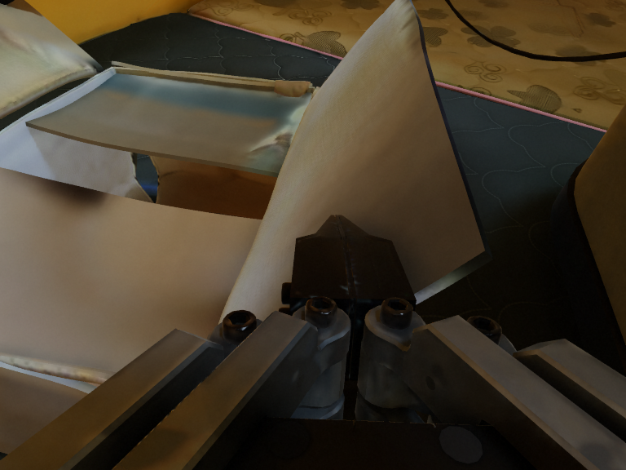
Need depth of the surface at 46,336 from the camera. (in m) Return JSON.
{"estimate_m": 0.197}

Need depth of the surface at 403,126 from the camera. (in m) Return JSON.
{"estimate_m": 0.144}

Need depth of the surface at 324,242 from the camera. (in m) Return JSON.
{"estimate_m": 0.094}

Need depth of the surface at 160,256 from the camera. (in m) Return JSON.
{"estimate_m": 0.239}

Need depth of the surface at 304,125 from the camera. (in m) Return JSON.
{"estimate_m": 0.274}

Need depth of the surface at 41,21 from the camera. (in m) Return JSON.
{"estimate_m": 0.391}

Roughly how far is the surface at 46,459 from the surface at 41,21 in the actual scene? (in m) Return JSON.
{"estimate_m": 0.494}

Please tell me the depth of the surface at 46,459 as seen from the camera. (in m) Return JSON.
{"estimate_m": 0.034}

